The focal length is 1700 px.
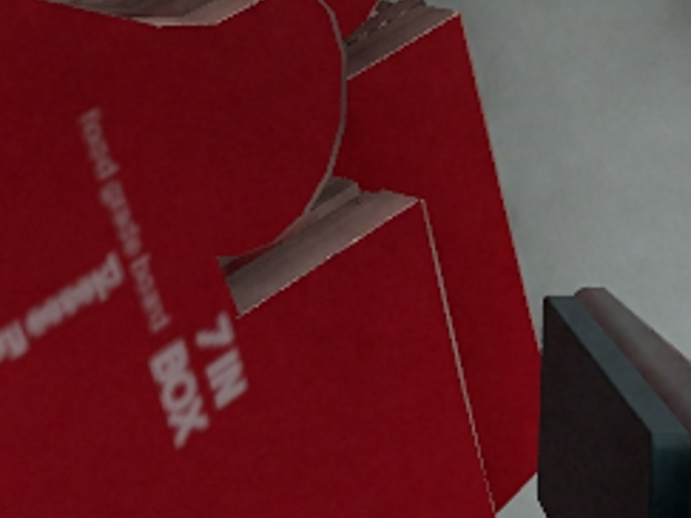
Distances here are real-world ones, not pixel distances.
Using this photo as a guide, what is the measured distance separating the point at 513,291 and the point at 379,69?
0.222 feet

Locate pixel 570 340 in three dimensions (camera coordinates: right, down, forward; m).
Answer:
(0.021, 0.007, 0.161)

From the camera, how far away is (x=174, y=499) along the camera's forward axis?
253 mm

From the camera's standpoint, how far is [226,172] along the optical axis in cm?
24.6

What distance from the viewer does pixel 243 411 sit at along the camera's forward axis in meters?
0.259

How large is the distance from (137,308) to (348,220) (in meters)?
0.049

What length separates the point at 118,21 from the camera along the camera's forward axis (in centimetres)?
22.6

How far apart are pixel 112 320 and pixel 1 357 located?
0.018 meters

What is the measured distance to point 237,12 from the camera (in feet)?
0.789

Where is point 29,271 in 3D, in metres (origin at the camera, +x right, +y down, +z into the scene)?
(-0.042, 0.002, 0.226)

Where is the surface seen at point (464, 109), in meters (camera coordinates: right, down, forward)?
(0.024, -0.030, 0.347)

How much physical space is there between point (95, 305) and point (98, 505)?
0.097 ft

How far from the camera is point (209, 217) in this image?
0.245 m

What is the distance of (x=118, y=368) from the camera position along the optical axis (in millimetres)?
240

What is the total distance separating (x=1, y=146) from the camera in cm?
21.8

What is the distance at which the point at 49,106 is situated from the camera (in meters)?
0.222
